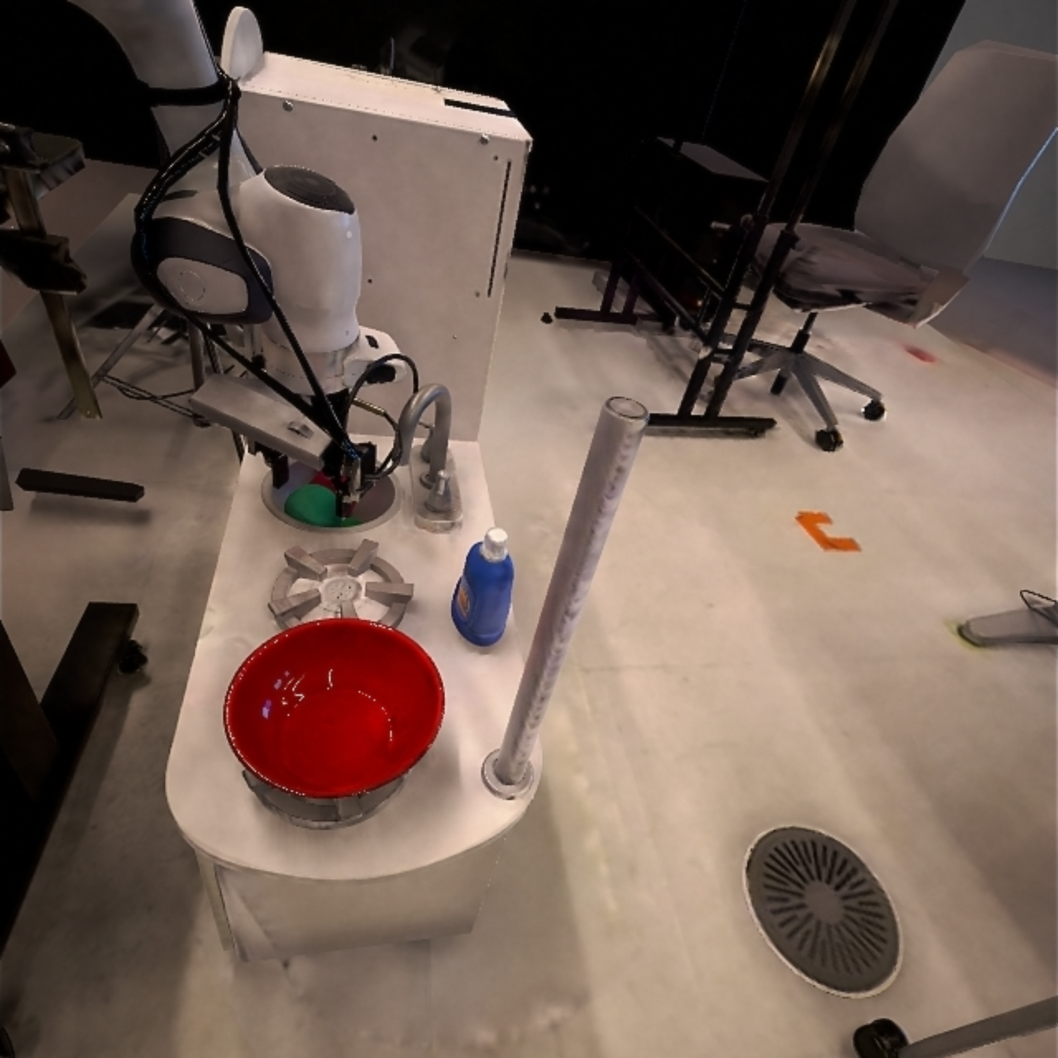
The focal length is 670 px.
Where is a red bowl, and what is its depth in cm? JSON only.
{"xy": [374, 721], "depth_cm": 54.6}
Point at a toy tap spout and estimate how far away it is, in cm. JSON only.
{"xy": [419, 404], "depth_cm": 69.0}
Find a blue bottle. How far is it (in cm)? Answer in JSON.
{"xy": [470, 607], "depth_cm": 63.4}
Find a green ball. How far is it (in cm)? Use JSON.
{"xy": [318, 496], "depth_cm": 75.6}
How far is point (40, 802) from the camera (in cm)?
79.8
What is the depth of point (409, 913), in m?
0.780
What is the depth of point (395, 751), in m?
0.524
